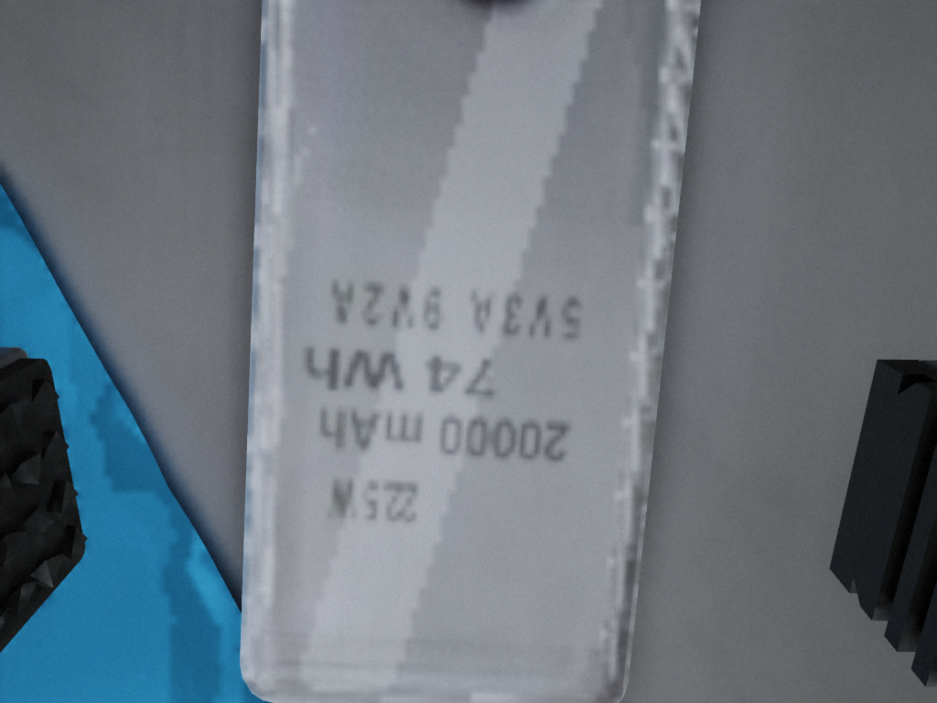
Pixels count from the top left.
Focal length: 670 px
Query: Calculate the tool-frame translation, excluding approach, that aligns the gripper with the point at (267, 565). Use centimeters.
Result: Just 3.3 cm left and 3.6 cm down.
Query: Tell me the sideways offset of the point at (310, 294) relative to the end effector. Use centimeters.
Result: Estimate: 2.5 cm left.
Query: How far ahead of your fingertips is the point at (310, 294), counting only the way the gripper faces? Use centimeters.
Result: The point at (310, 294): 4.2 cm.
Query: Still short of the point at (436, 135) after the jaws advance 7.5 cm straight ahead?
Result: No
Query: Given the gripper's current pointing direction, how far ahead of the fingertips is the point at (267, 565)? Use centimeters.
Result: 3.2 cm along the approach axis.
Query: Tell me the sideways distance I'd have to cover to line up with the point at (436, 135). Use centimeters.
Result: 0.5 cm left, approximately.
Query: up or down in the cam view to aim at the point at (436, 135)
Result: In the picture, up.
